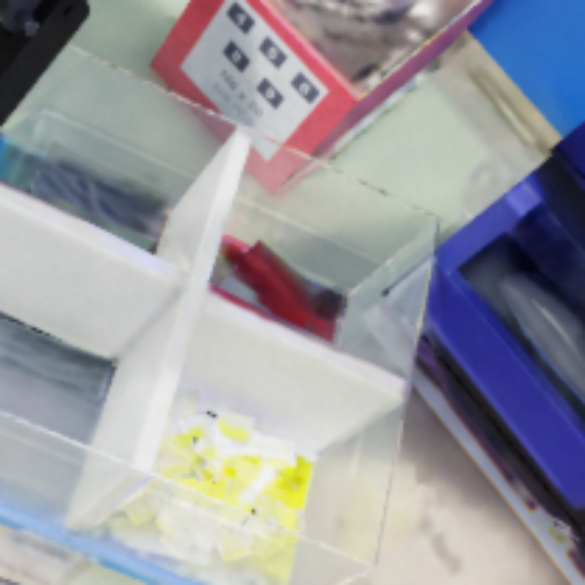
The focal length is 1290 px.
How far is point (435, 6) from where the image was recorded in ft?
2.145

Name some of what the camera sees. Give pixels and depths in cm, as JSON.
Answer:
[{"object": "blue plastic parts bins", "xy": [449, 337], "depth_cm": 56.6}, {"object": "clear plastic parts bin", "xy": [132, 295], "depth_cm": 50.5}]

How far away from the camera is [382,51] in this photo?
2.093 feet

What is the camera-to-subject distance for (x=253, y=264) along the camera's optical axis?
23.46 inches

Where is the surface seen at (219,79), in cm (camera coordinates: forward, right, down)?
(62.0, -3.5, -10.3)

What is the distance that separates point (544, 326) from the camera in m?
0.549

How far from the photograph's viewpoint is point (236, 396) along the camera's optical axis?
1.809ft

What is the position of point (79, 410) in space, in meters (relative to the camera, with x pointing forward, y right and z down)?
(0.545, -0.089, 0.049)

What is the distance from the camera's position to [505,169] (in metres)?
0.724

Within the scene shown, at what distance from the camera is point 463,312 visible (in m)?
0.552

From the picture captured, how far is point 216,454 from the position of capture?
53.8 cm
